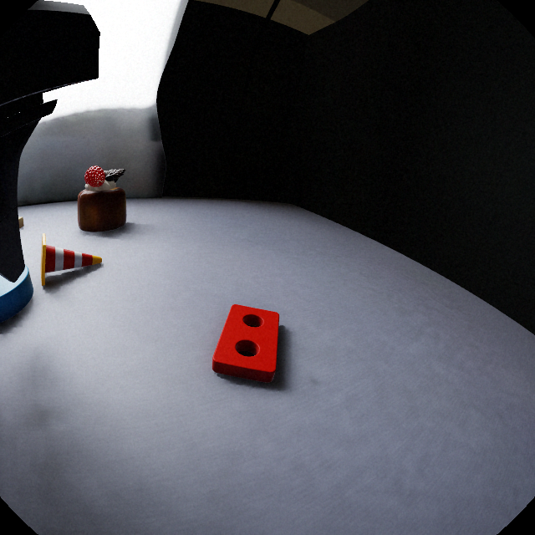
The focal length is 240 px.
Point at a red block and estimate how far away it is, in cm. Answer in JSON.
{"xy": [224, 359], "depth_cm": 8.9}
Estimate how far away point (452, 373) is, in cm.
10.2
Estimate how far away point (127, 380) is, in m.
0.075
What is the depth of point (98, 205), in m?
0.191
